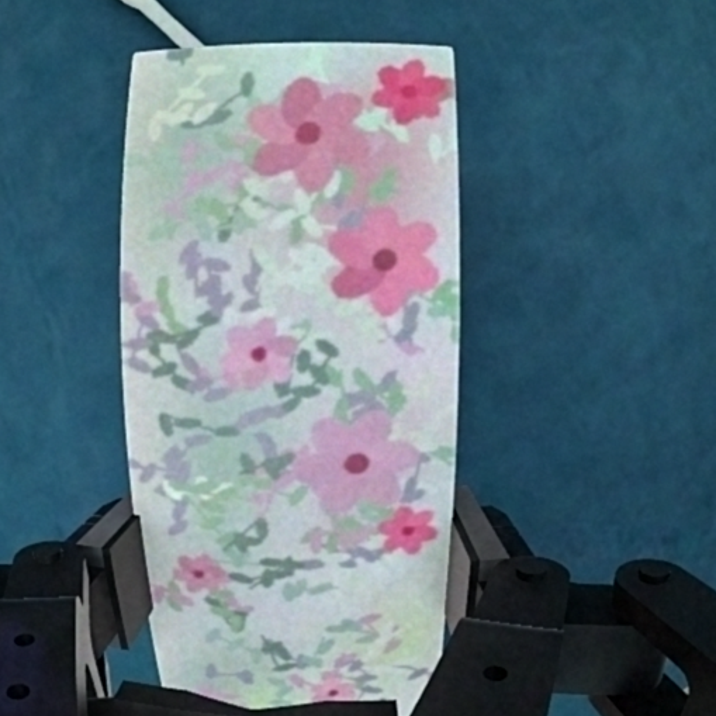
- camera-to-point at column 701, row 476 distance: 7.5 inches
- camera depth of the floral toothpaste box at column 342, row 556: 3.9 inches
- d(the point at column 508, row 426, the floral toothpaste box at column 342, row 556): 4.1 inches
